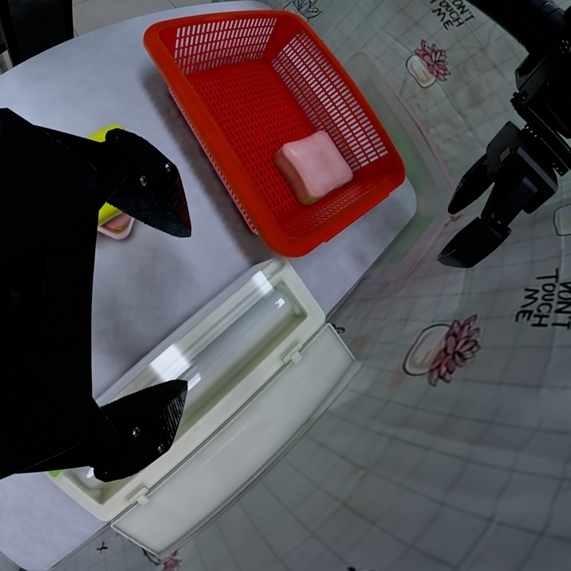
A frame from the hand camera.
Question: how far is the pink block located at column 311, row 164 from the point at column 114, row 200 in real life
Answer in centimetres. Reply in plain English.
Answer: The distance is about 30.3 centimetres.

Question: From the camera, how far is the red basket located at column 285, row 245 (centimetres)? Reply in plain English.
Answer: 26.3 centimetres.

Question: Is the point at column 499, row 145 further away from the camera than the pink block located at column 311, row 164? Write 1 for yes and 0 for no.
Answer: 0

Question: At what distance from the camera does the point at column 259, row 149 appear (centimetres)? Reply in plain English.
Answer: It's roughly 37.3 centimetres from the lens.

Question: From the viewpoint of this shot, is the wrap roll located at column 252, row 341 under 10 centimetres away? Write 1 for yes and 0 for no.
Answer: 0

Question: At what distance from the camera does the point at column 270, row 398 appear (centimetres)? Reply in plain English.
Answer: That's 28.1 centimetres.

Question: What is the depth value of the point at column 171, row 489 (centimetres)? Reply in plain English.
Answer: The point at column 171, row 489 sits about 22.2 centimetres away.

